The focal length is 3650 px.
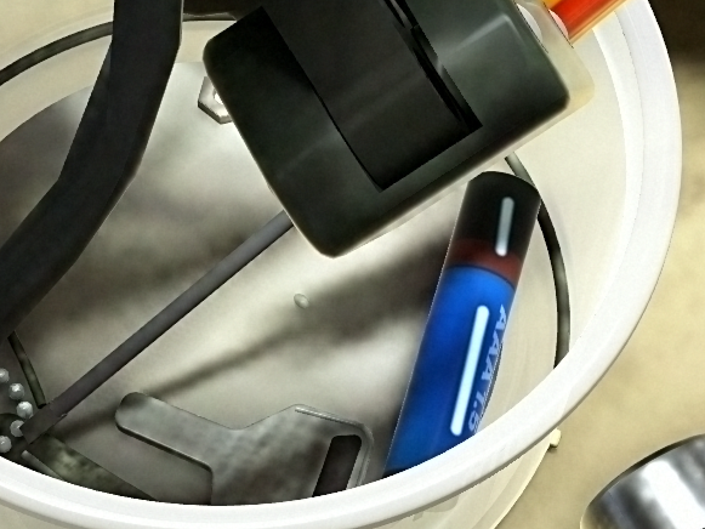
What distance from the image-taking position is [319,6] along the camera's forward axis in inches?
12.81

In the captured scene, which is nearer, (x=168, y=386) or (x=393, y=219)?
(x=393, y=219)

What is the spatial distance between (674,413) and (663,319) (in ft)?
0.05

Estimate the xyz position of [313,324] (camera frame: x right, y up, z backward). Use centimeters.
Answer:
(-0.5, -0.8, -50.1)

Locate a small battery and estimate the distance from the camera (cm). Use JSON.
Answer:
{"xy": [468, 360], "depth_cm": 48.7}

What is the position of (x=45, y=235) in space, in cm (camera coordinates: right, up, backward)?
(-2.3, 0.2, -27.0)

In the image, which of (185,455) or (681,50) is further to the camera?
(681,50)

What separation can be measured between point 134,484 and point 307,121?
171 millimetres

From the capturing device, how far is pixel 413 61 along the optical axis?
0.32m

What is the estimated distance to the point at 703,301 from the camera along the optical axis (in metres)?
0.51

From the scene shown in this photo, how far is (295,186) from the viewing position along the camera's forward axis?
1.068ft

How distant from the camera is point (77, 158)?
26.9 cm

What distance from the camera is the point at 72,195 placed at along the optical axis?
269 millimetres

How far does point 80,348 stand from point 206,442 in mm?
23

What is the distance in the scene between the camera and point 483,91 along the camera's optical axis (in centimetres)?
32.3

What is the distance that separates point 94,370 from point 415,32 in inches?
6.47

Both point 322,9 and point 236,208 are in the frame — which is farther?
point 236,208

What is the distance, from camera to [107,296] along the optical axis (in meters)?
0.50
